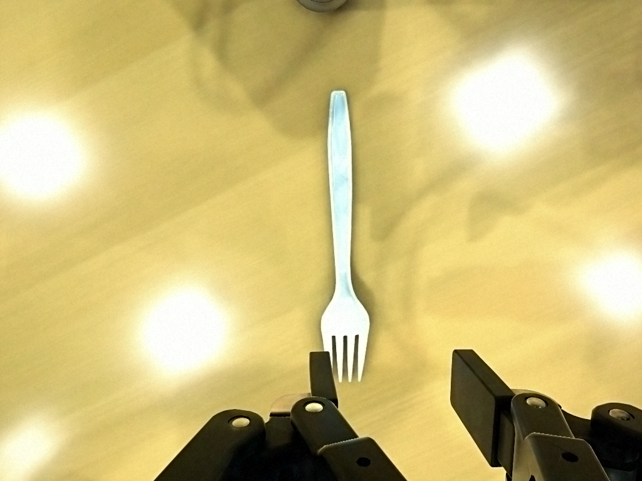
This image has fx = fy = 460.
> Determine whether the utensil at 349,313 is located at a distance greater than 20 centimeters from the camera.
Yes.
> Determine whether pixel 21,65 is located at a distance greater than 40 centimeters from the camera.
No.
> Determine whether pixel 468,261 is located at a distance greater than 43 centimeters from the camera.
No.
